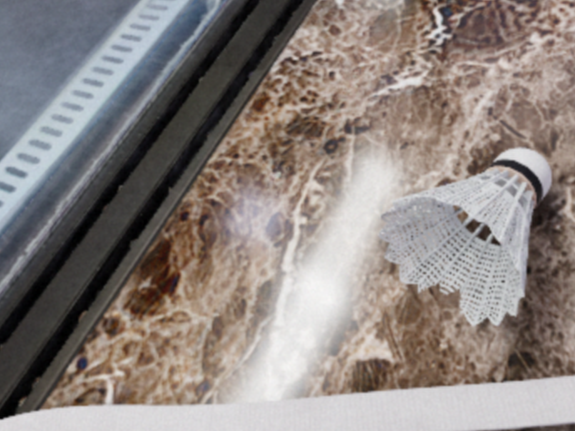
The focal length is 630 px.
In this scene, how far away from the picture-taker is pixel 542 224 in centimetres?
28.2

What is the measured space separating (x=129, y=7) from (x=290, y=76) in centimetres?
15.1

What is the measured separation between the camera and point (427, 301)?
0.27 m

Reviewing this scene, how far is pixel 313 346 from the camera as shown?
274 millimetres

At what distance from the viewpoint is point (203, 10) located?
0.42m

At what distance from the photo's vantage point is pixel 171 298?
30.3cm

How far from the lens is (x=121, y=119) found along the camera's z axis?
14.85 inches

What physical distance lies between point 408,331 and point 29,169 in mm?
240

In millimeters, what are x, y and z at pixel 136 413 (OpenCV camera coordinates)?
(-63, 83, 268)

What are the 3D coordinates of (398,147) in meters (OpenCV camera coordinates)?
(0.057, -0.035, 0.323)

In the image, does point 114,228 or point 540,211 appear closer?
point 540,211

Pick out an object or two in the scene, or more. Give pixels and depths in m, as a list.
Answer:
- white shuttlecock (520, 172): 0.266 m

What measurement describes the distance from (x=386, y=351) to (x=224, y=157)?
141mm

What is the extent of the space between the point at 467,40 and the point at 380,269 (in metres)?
0.15

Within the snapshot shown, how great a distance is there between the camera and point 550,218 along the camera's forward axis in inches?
11.15

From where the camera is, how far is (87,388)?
0.940 ft

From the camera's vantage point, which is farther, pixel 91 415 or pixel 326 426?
pixel 91 415

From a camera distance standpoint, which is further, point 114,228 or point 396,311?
point 114,228
